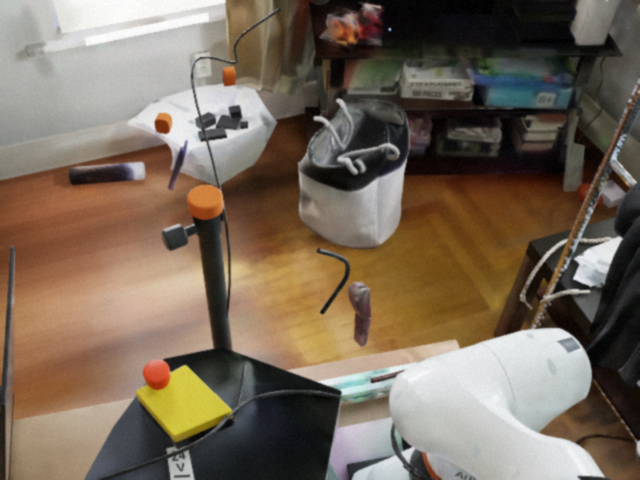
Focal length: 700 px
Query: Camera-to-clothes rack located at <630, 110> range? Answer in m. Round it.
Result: approximately 1.4m
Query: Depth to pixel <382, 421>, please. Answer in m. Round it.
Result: approximately 1.2m
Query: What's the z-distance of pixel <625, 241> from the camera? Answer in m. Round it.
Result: approximately 1.5m
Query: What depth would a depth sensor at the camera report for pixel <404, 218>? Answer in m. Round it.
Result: approximately 2.6m
